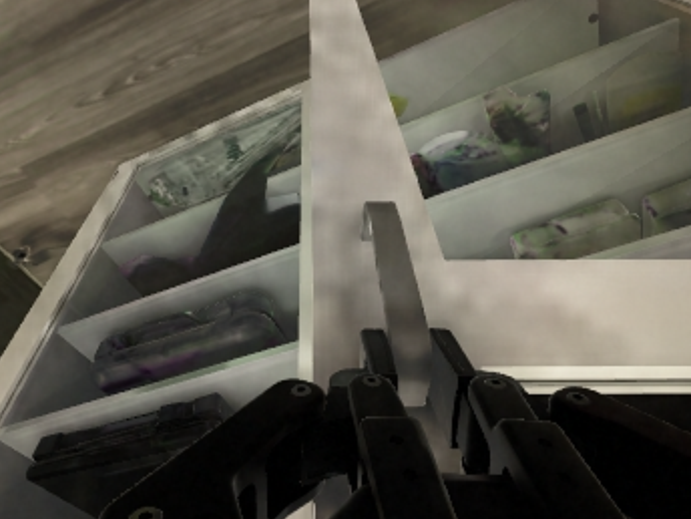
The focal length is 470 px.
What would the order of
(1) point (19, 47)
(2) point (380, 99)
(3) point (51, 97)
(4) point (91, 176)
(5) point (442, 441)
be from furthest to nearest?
(4) point (91, 176), (3) point (51, 97), (1) point (19, 47), (2) point (380, 99), (5) point (442, 441)

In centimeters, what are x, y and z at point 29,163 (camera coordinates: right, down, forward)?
(-96.5, -29.1, 137.1)

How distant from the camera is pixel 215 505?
0.079 metres

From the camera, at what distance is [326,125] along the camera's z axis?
34.0cm

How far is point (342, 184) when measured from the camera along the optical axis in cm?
27.9

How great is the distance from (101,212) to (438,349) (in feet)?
3.515

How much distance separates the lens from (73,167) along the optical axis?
139.0 cm

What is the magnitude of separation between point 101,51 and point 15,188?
0.566 meters

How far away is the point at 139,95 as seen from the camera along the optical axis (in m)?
1.268

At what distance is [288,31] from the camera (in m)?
1.197

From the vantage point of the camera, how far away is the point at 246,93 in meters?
1.289

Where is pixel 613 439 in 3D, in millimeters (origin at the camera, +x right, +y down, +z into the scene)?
(59, 40, 110)

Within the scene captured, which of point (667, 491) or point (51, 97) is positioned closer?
point (667, 491)

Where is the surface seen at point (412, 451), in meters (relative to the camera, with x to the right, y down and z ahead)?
(0.012, 0.036, 0.089)

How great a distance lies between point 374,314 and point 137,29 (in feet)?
4.134

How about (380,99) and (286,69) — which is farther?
(286,69)

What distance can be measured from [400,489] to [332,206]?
19.4 centimetres

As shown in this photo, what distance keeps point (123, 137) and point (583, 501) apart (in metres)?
1.492

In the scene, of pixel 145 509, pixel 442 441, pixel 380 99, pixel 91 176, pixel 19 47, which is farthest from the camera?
pixel 91 176

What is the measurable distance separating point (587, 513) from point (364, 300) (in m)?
0.132

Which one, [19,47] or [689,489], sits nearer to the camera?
[689,489]

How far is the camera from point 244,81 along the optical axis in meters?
1.267

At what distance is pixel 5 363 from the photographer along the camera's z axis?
28.40 inches
